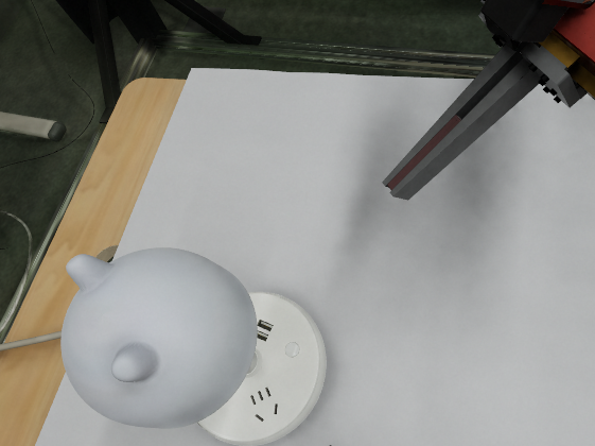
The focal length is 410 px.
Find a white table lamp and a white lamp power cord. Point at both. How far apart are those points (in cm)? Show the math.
White table lamp: at (133, 326), depth ≈ 16.4 cm
White lamp power cord: at (14, 345), depth ≈ 38.9 cm
Gap across the image ≈ 22.5 cm
Depth gap = 38.9 - 16.4 = 22.5 cm
Distance = sqrt(gap across the image^2 + depth gap^2) = sqrt(22.5^2 + 22.5^2) = 31.8 cm
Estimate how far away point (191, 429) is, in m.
0.340
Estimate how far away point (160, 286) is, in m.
0.174
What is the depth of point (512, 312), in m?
0.334
